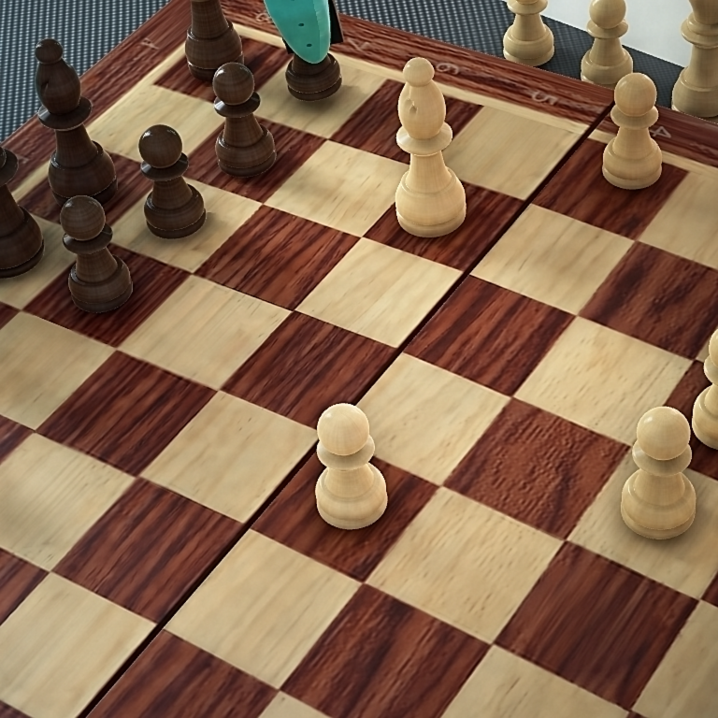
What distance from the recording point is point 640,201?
44.6 cm

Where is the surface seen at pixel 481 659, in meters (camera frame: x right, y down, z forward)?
(0.024, 0.060, 0.351)

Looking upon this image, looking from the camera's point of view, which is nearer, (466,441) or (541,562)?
(541,562)

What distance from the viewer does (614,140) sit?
0.449m

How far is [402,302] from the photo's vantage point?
426 millimetres

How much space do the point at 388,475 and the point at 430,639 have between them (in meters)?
0.045

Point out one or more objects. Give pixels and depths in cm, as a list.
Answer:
- cream pawn (633,141): 44.3 cm
- dark brown bishop (90,177): 45.8 cm
- dark brown pawn (96,280): 43.0 cm

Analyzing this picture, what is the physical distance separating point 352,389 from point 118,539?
0.065 m

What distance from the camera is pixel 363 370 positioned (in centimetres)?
41.0

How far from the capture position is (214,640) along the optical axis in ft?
1.178

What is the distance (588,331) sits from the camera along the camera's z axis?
0.414 m

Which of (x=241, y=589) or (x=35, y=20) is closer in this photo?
(x=241, y=589)

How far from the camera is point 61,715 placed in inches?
13.72

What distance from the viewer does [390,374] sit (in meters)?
0.409

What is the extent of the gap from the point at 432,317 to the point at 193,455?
0.068 metres

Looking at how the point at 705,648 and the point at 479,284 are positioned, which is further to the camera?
the point at 479,284

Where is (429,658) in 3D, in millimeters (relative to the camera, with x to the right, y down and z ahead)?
(14, 60, 352)

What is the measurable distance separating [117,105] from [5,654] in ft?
0.624
